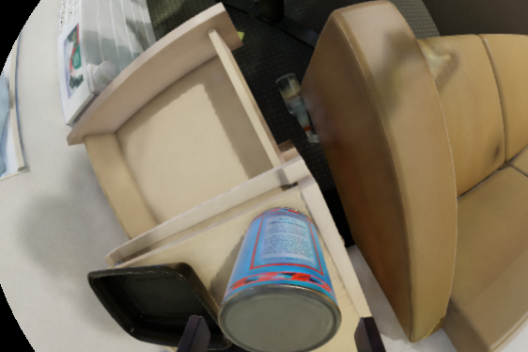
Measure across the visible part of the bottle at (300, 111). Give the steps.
True span ≈ 30.3 cm
Edge pixels: (283, 75), (314, 142)
Span in the image = √((314 - 283)² + (142 - 75)²) = 74 px
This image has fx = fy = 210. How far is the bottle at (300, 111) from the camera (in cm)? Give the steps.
Depth = focal length × true span / span in the image = 210 × 30.3 / 74 = 86.0 cm
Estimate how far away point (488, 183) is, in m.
0.468
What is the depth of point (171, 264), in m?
0.211
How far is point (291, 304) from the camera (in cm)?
9.9
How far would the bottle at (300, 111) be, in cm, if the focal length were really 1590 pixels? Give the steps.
Depth = focal length × true span / span in the image = 1590 × 30.3 / 74 = 651.0 cm
